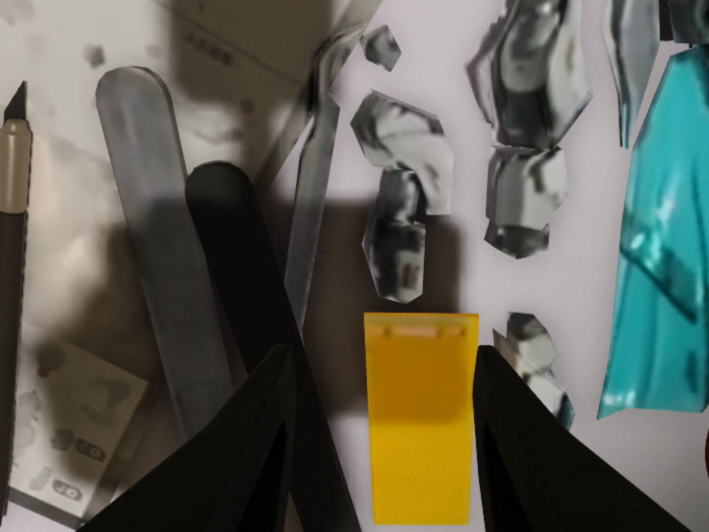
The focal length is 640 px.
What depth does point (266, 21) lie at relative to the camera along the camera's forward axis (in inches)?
7.05

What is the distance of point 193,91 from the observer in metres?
0.187

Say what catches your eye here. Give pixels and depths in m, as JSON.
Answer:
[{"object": "gray sanding stick", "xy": [145, 99], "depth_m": 0.185}, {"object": "gray tweezers", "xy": [299, 251], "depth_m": 0.199}, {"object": "yellow card", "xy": [435, 369], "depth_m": 0.210}]

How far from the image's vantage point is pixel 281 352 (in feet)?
0.396

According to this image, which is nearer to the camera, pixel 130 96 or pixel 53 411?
pixel 130 96

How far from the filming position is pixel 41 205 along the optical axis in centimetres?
20.3

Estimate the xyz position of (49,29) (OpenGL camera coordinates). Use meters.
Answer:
(-0.085, 0.066, -0.185)

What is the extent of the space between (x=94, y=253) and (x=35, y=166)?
0.030 m

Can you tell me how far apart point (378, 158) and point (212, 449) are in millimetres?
115

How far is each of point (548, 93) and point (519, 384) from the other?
0.302 feet

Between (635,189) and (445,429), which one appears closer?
(635,189)

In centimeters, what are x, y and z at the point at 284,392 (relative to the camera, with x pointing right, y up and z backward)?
(-1.3, -2.3, -11.7)

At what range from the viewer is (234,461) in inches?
3.36

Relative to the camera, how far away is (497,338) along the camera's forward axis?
20.6cm

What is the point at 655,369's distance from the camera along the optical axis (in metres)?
0.205

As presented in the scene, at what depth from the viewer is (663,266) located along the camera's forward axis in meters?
0.193

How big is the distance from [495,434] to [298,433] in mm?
125
